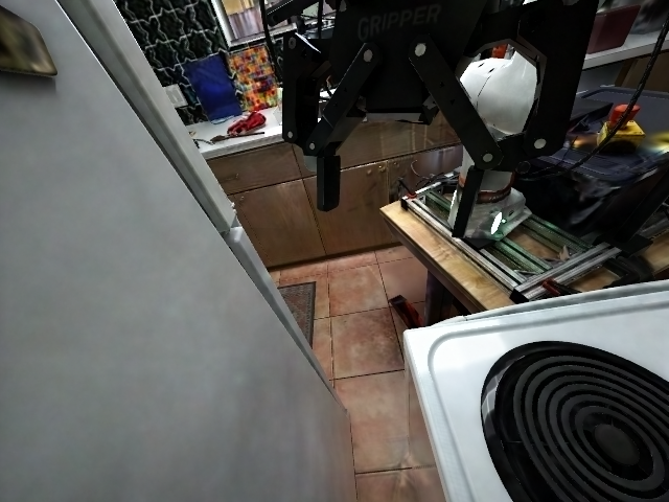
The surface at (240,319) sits 33.0 centimeters from the camera.
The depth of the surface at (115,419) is 15.6 centimeters.
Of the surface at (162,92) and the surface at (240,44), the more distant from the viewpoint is the surface at (240,44).
